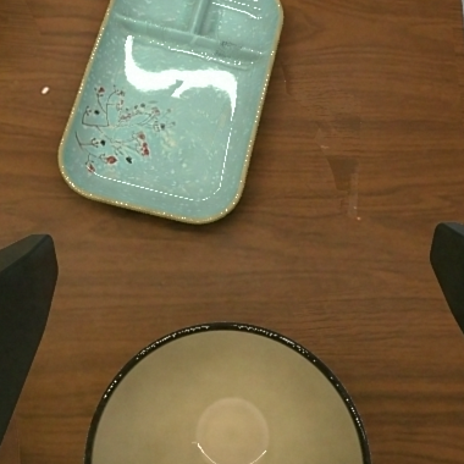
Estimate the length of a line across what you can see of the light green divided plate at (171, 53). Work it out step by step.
Real size ≈ 13.6 cm
Edge pixels: (86, 66), (261, 109)
Apparent size = √((261 − 86)² + (109 − 66)²) = 180 px
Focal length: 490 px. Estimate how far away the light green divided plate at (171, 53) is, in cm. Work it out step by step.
Distance = focal length × real size / apparent size = 490 × 13.6 / 180 = 37.0 cm
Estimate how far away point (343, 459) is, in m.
0.229
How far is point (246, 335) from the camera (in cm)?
22.9
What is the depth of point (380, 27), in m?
0.434
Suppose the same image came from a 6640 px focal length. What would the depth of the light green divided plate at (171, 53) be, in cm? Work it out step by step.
Distance = focal length × real size / apparent size = 6640 × 13.6 / 180 = 501.7 cm
